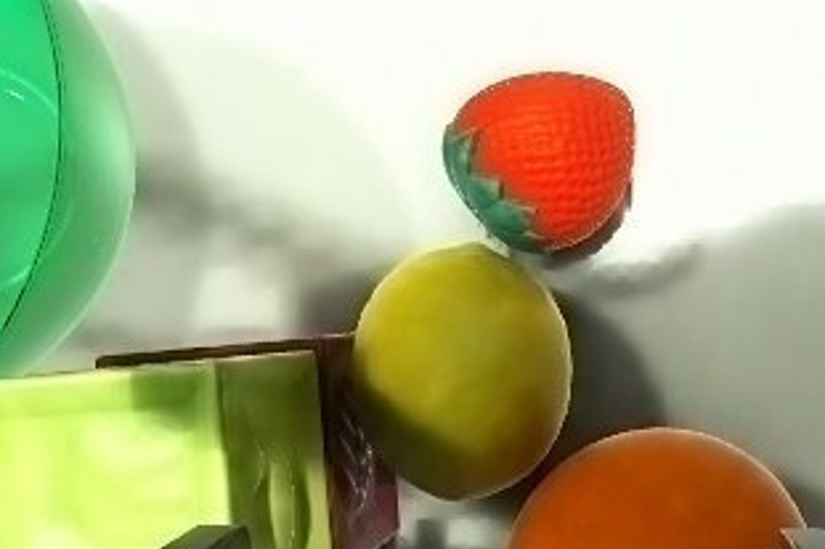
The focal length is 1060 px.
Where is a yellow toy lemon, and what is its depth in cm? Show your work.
Pixel: (473, 412)
Edge pixels: (431, 252), (492, 493)
Apparent span = sqrt((492 - 431)**2 + (493 - 252)**2) = 249 px
True span ~ 5.8 cm
Depth = focal length * true span / apparent span = 1060 * 5.8 / 249 = 24.7 cm
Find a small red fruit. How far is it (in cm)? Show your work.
Pixel: (542, 141)
Edge pixels: (477, 218), (612, 83)
Apparent span = sqrt((612 - 477)**2 + (218 - 83)**2) = 191 px
True span ~ 4.6 cm
Depth = focal length * true span / apparent span = 1060 * 4.6 / 191 = 25.5 cm
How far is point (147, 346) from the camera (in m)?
0.295
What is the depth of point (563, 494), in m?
0.228
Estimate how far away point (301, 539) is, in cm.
22.4
